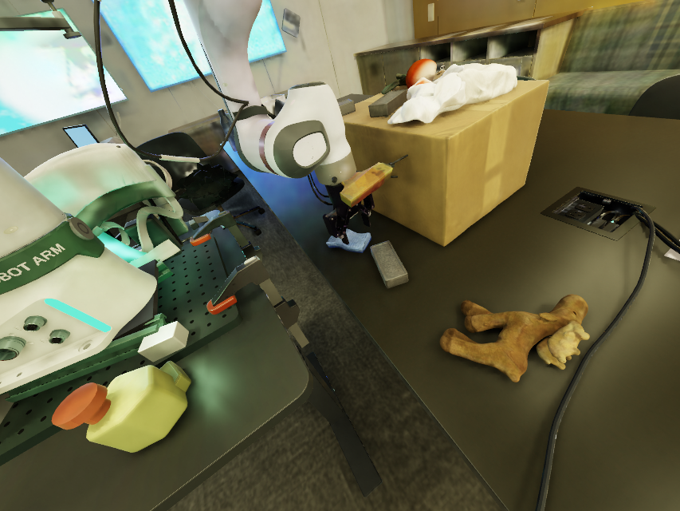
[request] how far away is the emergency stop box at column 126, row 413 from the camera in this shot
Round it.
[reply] roughly 26 cm
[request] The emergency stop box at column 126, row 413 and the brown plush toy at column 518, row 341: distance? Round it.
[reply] roughly 48 cm
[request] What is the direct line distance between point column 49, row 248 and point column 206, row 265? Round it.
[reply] roughly 21 cm
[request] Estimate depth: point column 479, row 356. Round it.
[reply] roughly 37 cm
